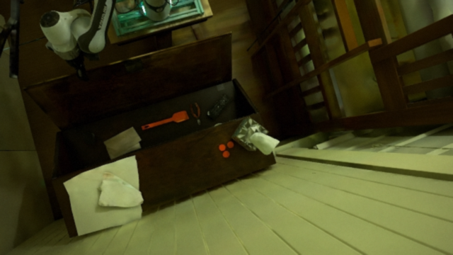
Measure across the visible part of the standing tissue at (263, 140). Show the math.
Actual size ≈ 10.7 cm
Edge pixels: (254, 133), (273, 148)
Apparent size = √((273 − 254)² + (148 − 133)²) = 24 px
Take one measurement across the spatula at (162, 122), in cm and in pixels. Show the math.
Actual size ≈ 26.1 cm
Edge pixels: (142, 129), (187, 114)
Apparent size = √((187 − 142)² + (129 − 114)²) = 47 px
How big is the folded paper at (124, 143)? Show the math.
Actual size ≈ 18.4 cm
Edge pixels: (107, 152), (139, 136)
Apparent size = √((139 − 107)² + (152 − 136)²) = 36 px
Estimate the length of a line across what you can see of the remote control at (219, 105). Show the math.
Actual size ≈ 16.1 cm
Edge pixels: (209, 117), (228, 96)
Apparent size = √((228 − 209)² + (117 − 96)²) = 28 px
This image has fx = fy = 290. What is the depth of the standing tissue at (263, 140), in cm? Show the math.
Depth = focal length × actual size / apparent size = 290 × 10.7 / 24 = 129.3 cm
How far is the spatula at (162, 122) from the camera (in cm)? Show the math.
Depth = focal length × actual size / apparent size = 290 × 26.1 / 47 = 161.0 cm
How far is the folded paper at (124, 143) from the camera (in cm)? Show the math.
Depth = focal length × actual size / apparent size = 290 × 18.4 / 36 = 148.2 cm
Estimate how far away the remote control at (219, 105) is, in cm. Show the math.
Depth = focal length × actual size / apparent size = 290 × 16.1 / 28 = 166.8 cm
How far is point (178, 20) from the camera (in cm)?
169.6
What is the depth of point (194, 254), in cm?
73.6
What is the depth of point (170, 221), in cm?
112.5
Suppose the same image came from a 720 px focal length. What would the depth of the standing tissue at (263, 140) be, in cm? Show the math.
Depth = focal length × actual size / apparent size = 720 × 10.7 / 24 = 321.0 cm
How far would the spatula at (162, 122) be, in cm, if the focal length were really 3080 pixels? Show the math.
Depth = focal length × actual size / apparent size = 3080 × 26.1 / 47 = 1710.4 cm
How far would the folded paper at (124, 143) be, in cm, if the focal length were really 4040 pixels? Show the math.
Depth = focal length × actual size / apparent size = 4040 × 18.4 / 36 = 2064.9 cm
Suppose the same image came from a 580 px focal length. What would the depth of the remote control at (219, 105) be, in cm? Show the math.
Depth = focal length × actual size / apparent size = 580 × 16.1 / 28 = 333.5 cm
